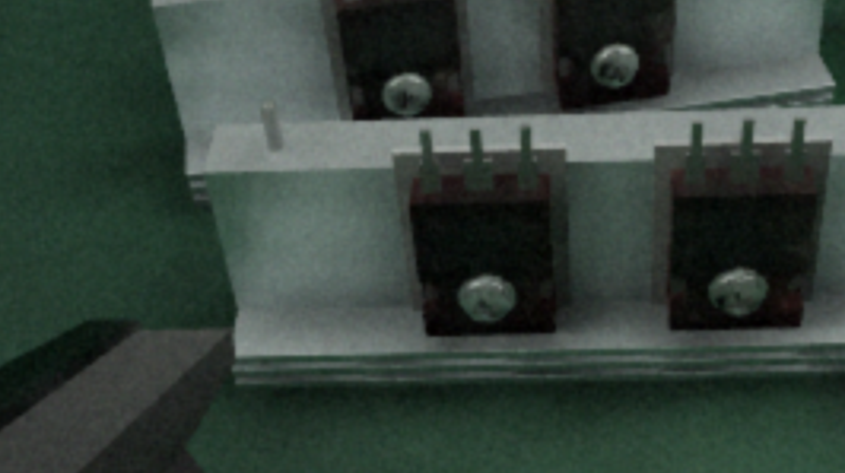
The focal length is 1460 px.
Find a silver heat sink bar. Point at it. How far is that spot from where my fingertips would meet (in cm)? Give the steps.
Where the fingertips would meet: pixel (594, 422), depth: about 11.9 cm
Silver heat sink bar: pixel (471, 207), depth: about 16.3 cm
Ahead = object depth - fingertip depth = 16.3 - 11.9 = 4.4 cm
Right of the fingertips: about -1.1 cm
Down from the fingertips: about -2.1 cm
Distance = sqrt(ahead^2 + right^2 + down^2) = sqrt(4.4^2 + (-1.1)^2 + (-2.1)^2) = 5.0 cm
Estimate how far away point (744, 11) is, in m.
0.209
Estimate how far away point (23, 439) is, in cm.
8.5
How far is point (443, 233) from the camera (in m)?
0.166
